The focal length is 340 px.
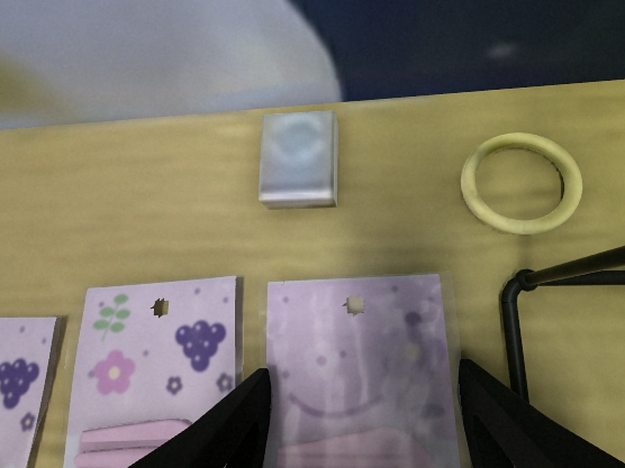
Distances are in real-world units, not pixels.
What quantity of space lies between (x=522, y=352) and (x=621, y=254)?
0.051 metres

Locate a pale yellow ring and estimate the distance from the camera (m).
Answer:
(497, 143), 0.119 m

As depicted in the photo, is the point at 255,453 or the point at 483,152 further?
the point at 483,152

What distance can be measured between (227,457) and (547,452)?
0.063 meters

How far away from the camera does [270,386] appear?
0.108 meters

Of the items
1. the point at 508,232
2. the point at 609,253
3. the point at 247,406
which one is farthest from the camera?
the point at 508,232

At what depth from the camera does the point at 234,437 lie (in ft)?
0.262

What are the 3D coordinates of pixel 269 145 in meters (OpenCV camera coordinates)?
(-0.016, -0.033, 0.130)

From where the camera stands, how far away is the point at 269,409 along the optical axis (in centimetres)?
10.6

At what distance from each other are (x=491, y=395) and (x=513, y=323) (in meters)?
0.035

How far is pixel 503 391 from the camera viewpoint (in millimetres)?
75

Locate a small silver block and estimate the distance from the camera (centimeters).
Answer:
(304, 182), 12.2 centimeters

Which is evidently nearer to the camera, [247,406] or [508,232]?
[247,406]

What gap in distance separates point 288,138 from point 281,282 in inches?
2.10

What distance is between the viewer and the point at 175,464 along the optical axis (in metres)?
0.062

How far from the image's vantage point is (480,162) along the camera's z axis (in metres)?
0.119

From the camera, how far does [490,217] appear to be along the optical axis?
0.365 feet

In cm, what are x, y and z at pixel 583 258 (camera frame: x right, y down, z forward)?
(6.0, 0.5, 7.1)

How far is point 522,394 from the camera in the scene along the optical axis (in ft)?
0.308
